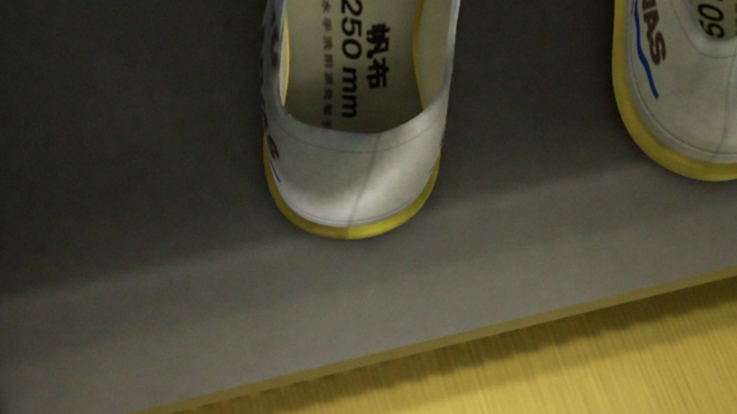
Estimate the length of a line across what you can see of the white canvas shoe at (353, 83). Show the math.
True size ≈ 6.6 cm
Opposite edges: (261, 83), (450, 83)
Size in the image = 450 - 261 = 189 px
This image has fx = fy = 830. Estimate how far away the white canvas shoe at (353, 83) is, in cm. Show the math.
Distance from the camera = focal length * true size / size in the image = 830 * 6.6 / 189 = 29.0 cm
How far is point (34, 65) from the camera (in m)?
0.332
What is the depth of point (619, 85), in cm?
33.6
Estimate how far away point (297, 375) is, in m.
0.298
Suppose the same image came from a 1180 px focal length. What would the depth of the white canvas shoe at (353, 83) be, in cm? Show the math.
Distance from the camera = focal length * true size / size in the image = 1180 * 6.6 / 189 = 41.2 cm
